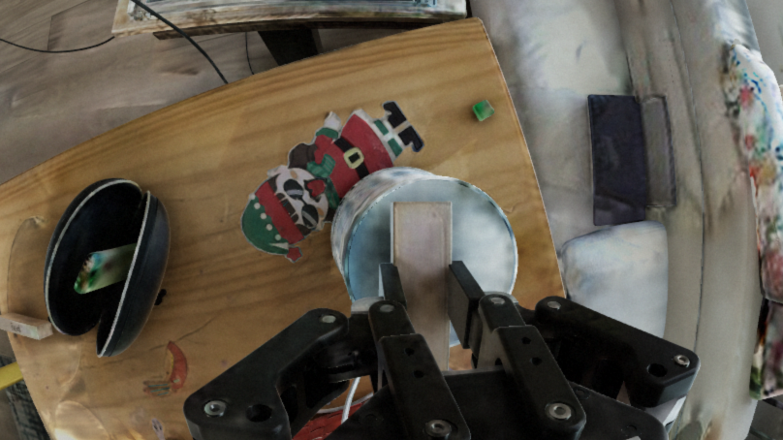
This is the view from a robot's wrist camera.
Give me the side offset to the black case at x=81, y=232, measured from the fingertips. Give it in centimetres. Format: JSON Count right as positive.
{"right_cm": -28.1}

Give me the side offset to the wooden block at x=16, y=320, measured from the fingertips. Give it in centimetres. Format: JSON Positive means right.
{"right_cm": -39.6}

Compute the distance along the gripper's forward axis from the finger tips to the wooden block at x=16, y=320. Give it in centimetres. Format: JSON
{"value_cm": 11.0}

